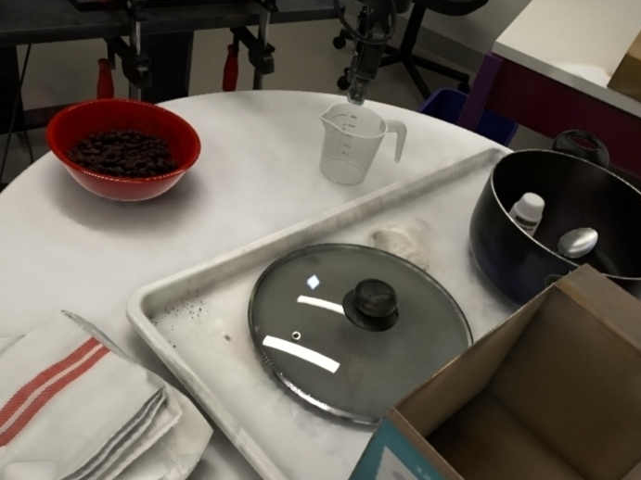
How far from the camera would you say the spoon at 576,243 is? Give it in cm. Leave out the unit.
88.9
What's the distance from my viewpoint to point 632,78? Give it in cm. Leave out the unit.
135.1
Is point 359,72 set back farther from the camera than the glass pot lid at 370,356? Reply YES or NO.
YES
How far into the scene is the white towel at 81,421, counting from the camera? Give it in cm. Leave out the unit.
51.2
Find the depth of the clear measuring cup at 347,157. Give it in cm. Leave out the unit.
85.8
